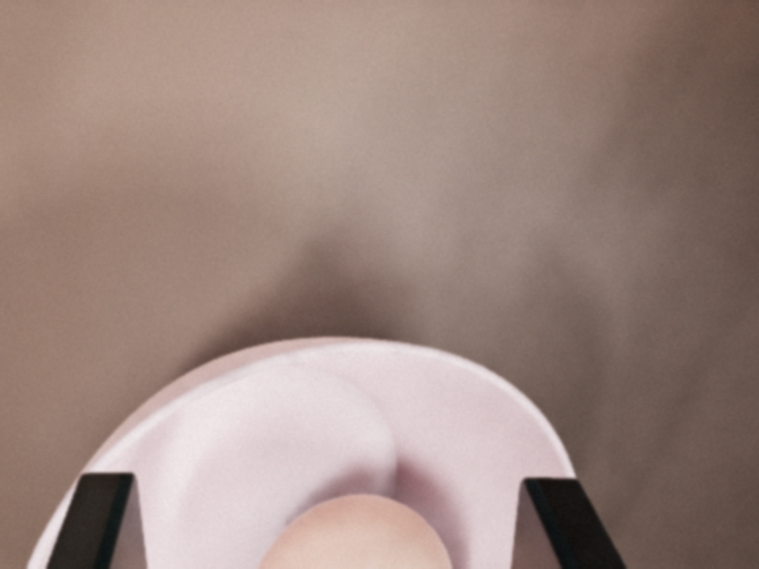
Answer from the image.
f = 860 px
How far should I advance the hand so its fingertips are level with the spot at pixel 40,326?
Approx. 74 mm.

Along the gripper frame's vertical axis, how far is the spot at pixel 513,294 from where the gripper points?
The gripper should go 10 mm down.

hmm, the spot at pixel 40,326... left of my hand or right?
For the spot at pixel 40,326, it's left.

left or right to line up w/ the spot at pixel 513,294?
For the spot at pixel 513,294, it's right.

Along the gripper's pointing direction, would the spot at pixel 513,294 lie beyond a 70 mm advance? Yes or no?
Yes.

